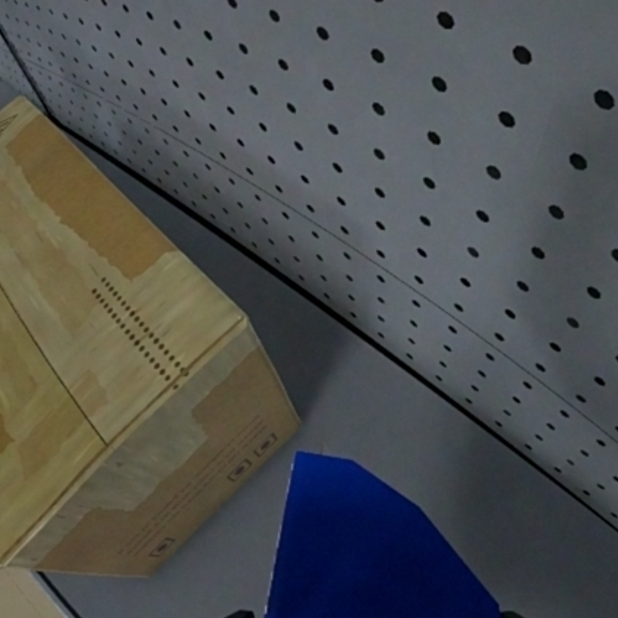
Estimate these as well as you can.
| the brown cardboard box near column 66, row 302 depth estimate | 224 millimeters |
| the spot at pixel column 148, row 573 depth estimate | 302 millimeters |
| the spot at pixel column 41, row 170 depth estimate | 269 millimeters |
